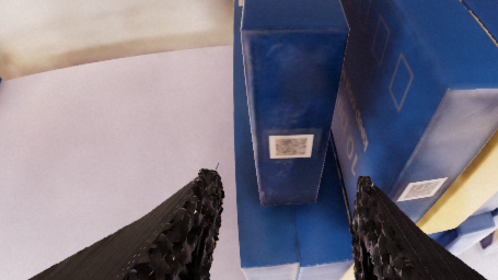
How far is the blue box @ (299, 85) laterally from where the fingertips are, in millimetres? right 3 mm
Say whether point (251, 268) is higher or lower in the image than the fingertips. lower
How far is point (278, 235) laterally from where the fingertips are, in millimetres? left 6 mm
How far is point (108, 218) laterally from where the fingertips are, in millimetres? left 162 mm
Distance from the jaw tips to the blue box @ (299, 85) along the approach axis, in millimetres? 9 mm
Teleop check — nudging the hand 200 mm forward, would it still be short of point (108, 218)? nope
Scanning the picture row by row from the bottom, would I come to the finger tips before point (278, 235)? nope
